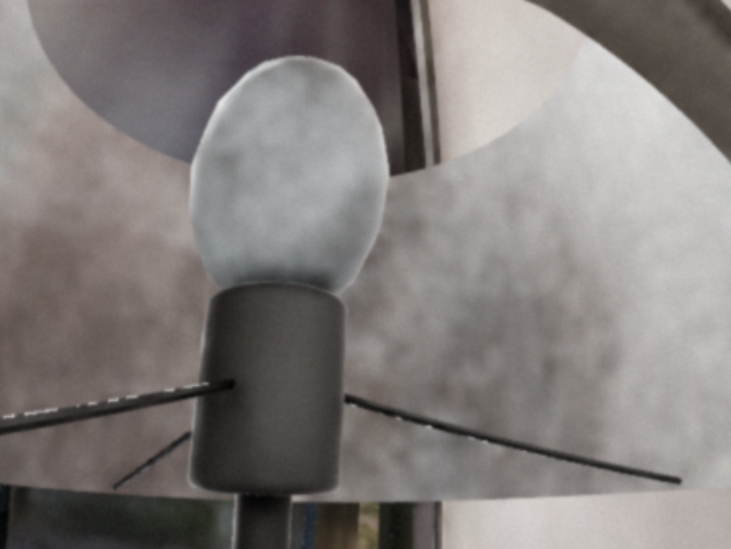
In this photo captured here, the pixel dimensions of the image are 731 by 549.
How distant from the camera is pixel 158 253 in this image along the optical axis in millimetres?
244

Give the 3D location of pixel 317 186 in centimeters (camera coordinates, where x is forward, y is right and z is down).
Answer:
(13.0, -1.2, -2.1)

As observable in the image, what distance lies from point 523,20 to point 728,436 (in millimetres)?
404

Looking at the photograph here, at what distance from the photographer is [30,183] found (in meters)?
0.185

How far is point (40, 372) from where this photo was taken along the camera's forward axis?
0.192 m

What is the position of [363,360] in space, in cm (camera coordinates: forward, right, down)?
(25.9, -0.1, 4.2)

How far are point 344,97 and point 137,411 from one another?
0.556 feet

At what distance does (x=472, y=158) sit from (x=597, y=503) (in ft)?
0.681

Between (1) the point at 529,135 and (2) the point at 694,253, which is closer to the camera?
(2) the point at 694,253

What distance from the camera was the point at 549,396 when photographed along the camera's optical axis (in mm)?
209

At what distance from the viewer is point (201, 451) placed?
0.374 feet

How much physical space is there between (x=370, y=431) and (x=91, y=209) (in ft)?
0.541

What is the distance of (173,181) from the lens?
0.832 ft

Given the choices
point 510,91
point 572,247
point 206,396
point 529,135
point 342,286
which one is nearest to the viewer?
point 206,396

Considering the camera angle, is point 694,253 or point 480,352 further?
point 480,352

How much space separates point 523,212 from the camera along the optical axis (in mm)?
231

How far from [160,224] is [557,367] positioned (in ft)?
0.627

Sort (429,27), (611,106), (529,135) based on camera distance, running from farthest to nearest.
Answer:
(429,27) > (529,135) > (611,106)

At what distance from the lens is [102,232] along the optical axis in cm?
22.2

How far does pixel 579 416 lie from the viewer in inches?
7.70

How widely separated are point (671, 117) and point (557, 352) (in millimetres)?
107

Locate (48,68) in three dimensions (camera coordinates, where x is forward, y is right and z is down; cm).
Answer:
(18.1, -12.7, -8.3)

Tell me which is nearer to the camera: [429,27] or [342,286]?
[342,286]
